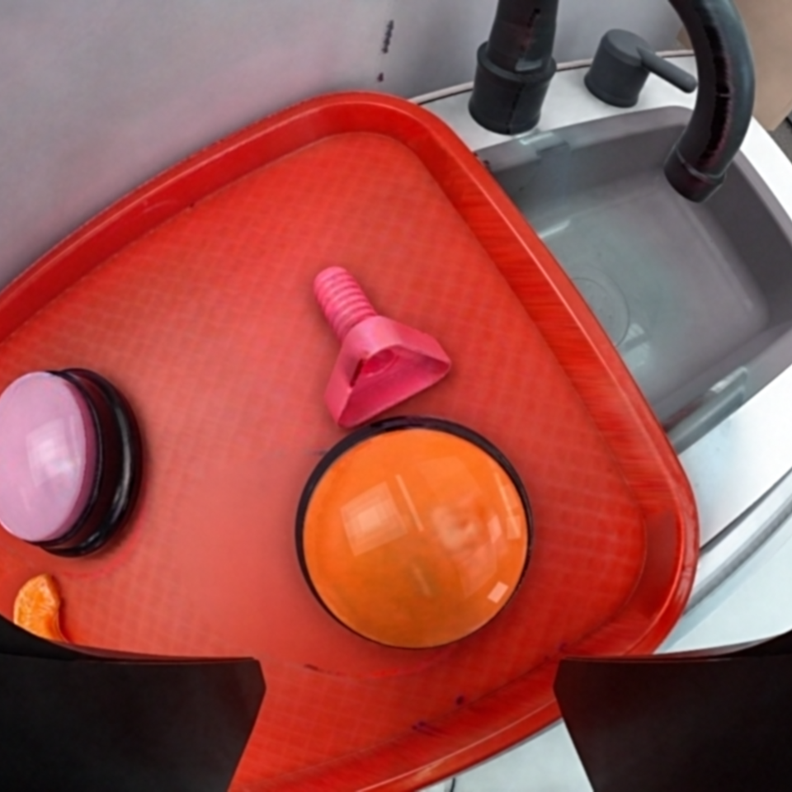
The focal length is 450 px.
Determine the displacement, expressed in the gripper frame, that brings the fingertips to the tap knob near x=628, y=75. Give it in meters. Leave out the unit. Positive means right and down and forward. +0.129, -0.232, +0.153
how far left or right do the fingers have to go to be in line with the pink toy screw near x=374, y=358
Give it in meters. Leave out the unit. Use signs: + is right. -0.013
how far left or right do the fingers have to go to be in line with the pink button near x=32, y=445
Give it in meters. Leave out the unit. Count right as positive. -0.146
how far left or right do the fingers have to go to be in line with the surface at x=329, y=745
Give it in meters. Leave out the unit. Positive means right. -0.033
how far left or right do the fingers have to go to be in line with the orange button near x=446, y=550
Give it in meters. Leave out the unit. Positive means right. +0.011
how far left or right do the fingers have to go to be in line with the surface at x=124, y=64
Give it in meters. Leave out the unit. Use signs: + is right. -0.116
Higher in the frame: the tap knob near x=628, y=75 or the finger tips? the tap knob near x=628, y=75
